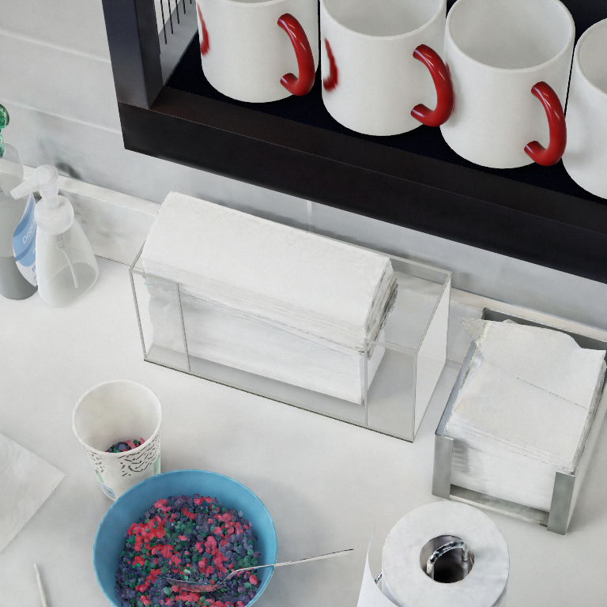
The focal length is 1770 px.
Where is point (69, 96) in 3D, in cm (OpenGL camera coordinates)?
(-23.8, 21.2, -181.0)

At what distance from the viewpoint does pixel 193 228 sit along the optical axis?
1.754 metres

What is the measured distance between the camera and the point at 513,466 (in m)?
1.715

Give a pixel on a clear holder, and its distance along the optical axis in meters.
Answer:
[402, 358], 1.719 meters

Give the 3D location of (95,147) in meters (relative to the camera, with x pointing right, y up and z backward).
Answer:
(-0.219, 0.164, -1.861)

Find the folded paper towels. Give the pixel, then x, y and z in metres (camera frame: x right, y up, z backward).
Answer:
(197, 225), at (-0.105, 0.077, -1.755)

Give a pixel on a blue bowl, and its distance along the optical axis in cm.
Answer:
(133,503), 173.3 cm

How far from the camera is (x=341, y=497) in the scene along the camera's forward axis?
178.9 centimetres

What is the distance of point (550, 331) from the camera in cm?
174.6

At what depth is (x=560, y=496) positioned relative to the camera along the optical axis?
5.583ft

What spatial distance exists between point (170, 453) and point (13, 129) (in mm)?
386

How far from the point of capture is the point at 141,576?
1.712 meters

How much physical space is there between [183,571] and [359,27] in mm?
667

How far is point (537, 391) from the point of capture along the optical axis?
171.6 centimetres

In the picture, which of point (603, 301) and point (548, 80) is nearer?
point (548, 80)

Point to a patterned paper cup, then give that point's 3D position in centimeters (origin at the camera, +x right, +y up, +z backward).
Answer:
(100, 410), at (-20.2, -10.7, -176.5)

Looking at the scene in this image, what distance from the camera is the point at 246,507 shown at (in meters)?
1.732

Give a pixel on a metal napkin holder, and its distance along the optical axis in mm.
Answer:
[556,521], 1739 mm

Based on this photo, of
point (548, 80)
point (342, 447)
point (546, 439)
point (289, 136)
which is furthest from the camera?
point (342, 447)

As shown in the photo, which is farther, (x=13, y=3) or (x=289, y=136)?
(x=13, y=3)

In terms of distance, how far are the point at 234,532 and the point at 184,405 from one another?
0.180 m

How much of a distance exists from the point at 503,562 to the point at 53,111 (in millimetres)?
741
